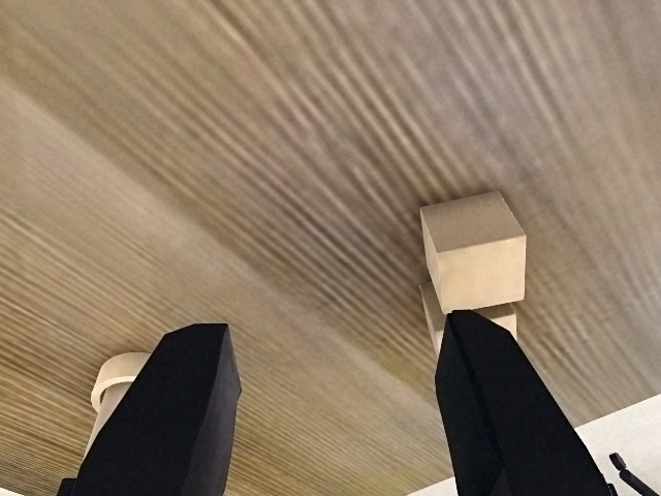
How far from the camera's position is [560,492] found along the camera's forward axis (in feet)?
0.258

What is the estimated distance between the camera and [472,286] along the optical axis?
0.175 metres

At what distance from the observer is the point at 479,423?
3.60 inches

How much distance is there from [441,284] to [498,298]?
0.075ft

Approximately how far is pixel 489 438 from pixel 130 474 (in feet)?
0.196

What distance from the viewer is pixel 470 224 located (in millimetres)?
173

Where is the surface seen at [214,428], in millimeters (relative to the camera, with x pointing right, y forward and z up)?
(-22, 96, -35)

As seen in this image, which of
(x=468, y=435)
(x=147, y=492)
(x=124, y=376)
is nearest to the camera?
(x=147, y=492)

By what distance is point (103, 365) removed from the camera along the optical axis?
22.8 cm

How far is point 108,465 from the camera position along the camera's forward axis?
8.1 cm

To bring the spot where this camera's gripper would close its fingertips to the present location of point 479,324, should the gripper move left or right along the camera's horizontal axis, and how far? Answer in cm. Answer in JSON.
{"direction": "right", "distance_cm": 3.1}

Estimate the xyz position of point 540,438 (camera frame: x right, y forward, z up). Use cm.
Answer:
(3.6, 8.6, -3.3)

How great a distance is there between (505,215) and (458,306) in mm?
36

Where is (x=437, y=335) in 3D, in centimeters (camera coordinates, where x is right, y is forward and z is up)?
(4.1, 19.1, -3.3)

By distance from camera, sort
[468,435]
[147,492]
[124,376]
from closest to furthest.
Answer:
1. [147,492]
2. [468,435]
3. [124,376]

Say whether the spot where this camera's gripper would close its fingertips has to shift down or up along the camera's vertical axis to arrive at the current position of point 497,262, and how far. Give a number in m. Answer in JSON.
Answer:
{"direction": "up", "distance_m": 0.019}

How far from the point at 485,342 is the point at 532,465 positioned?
2.8 cm

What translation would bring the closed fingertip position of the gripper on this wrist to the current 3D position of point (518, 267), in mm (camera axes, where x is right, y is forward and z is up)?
(62, 53, 17)

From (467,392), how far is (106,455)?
66 mm

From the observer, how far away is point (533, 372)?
0.323 ft

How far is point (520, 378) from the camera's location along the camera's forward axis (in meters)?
0.097

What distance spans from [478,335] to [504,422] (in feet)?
0.072

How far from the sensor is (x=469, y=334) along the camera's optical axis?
10.7 centimetres

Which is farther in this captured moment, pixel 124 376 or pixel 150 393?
pixel 124 376

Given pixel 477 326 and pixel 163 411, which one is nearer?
pixel 163 411

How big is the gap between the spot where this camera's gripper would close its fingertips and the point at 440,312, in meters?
0.089

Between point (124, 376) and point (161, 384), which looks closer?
point (161, 384)
